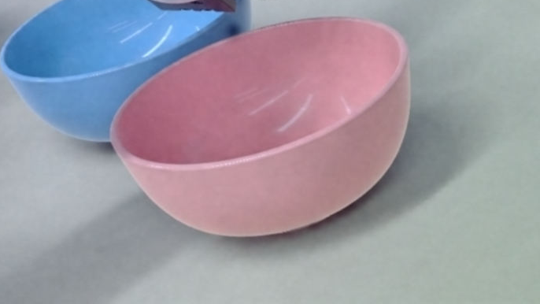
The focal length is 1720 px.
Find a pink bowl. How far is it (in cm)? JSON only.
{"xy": [261, 113], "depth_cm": 80.0}
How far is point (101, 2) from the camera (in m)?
0.931
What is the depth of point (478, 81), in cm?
80.7
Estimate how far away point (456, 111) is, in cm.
78.6
